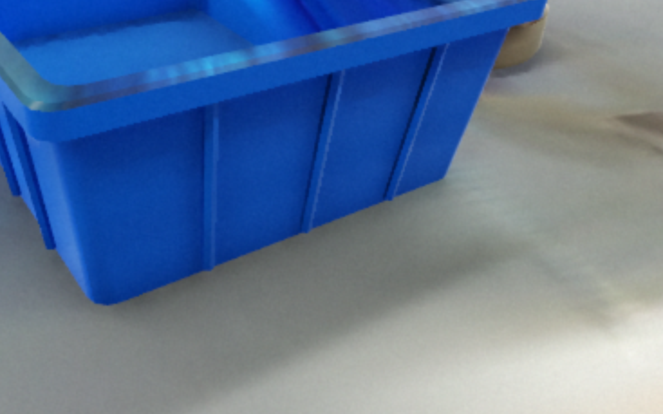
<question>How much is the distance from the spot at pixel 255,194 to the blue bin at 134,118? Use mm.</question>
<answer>roughly 49 mm</answer>
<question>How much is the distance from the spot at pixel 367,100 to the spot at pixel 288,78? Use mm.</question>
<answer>roughly 34 mm</answer>
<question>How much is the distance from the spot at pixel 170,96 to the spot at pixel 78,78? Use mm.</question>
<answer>roughly 140 mm</answer>
